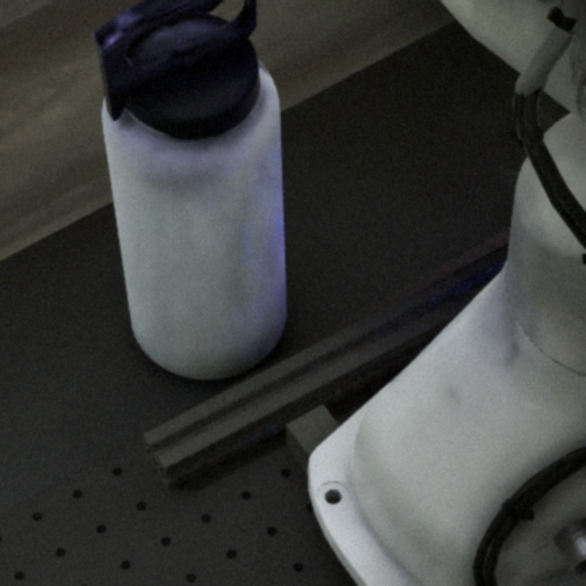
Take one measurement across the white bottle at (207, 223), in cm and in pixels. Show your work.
Actual size ≈ 8.7 cm
Edges: (119, 236), (283, 213)
Size in pixels = √((283 − 119)² + (236 − 213)²) = 166 px
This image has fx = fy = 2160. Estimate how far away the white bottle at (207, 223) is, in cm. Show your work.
Distance = focal length × actual size ÷ size in pixels = 2160 × 8.7 ÷ 166 = 113.2 cm
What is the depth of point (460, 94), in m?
1.311
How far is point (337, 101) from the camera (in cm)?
131.8
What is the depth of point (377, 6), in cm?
232.7
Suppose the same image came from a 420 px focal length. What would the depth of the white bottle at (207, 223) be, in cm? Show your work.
Distance = focal length × actual size ÷ size in pixels = 420 × 8.7 ÷ 166 = 22.0 cm
